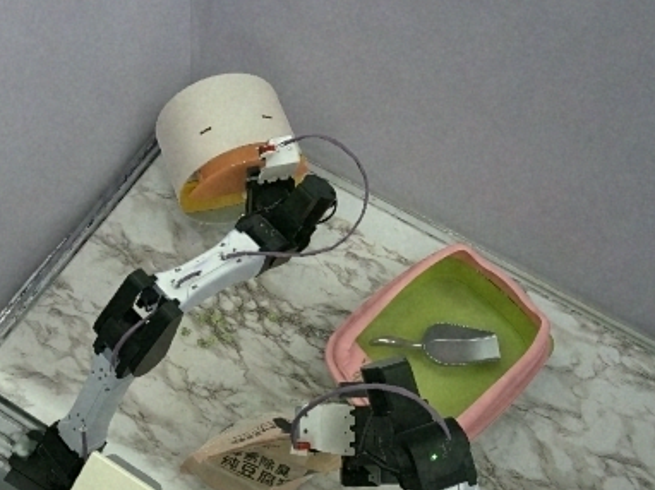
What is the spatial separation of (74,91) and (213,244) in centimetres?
41.3

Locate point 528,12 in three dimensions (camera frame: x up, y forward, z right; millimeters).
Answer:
(344, 1397, 297)

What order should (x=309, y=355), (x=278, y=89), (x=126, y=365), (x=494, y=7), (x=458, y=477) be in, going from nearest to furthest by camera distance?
(x=458, y=477)
(x=126, y=365)
(x=494, y=7)
(x=309, y=355)
(x=278, y=89)

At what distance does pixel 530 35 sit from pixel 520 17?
1.28 inches

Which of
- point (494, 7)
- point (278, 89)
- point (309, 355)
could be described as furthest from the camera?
point (278, 89)

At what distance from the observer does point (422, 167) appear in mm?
1777

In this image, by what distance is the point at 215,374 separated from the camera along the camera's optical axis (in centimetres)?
164.1

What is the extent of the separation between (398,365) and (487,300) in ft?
2.351

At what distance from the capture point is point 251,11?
168.9cm

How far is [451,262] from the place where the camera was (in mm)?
1764

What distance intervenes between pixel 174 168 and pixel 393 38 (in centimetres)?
44.7

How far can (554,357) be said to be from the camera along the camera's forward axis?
175.9cm

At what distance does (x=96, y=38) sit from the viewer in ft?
4.916

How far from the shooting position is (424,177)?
1.798m

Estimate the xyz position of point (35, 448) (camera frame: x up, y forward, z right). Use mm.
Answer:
(-332, 1498, -477)

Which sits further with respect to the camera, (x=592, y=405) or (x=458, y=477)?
(x=592, y=405)

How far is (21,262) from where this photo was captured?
65.34 inches

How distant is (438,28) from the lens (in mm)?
1504

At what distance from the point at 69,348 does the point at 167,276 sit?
1.509 ft

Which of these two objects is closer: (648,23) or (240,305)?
(648,23)

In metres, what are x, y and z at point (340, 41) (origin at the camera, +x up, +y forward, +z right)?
(0.358, 1.635, 0.022)

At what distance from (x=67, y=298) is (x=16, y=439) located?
270 mm
